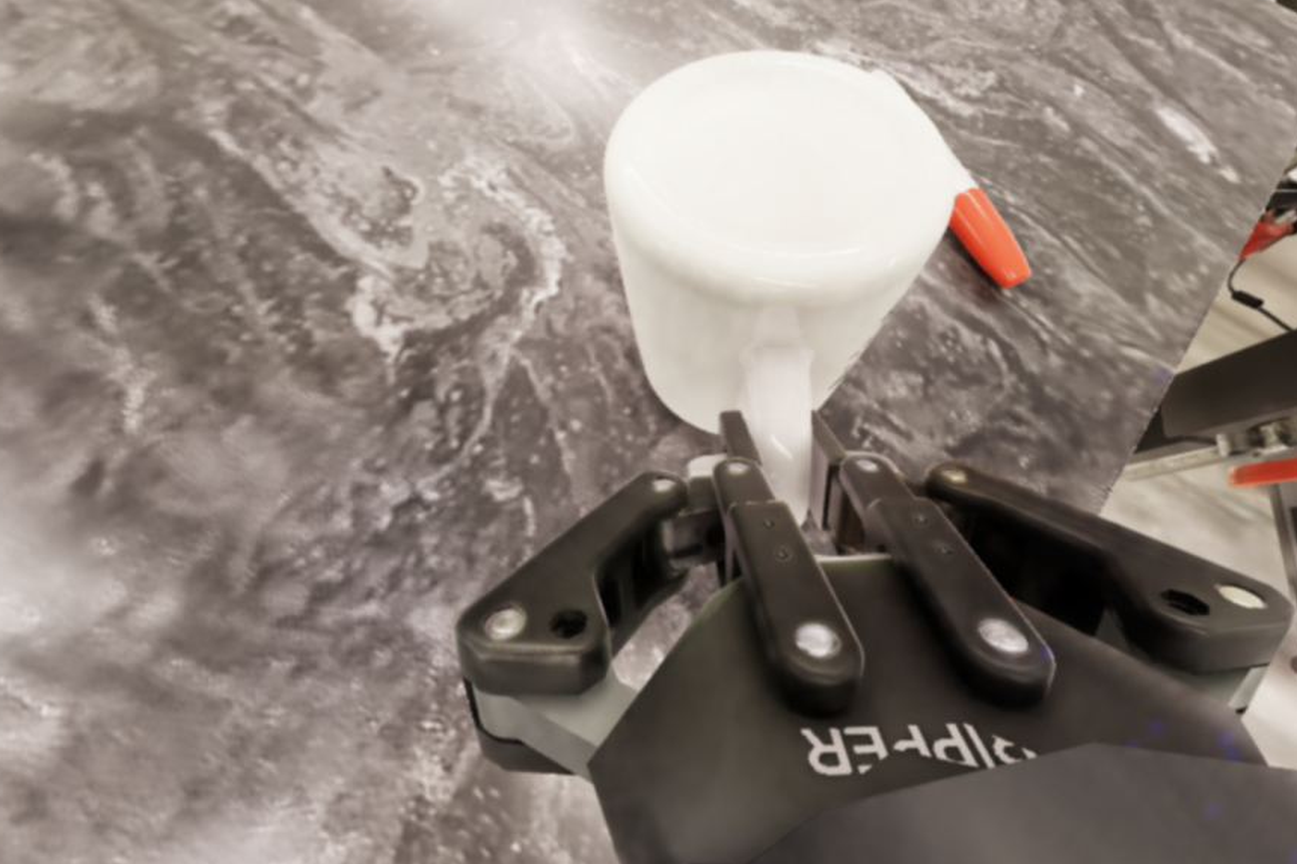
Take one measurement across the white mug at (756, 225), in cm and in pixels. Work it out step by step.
True span ≈ 12.7 cm
Edge pixels: (668, 408), (836, 60)
Span in the image = √((836 - 668)² + (408 - 60)²) = 386 px
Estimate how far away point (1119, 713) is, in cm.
6.6
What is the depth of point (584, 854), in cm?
19.4
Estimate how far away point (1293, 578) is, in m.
1.104
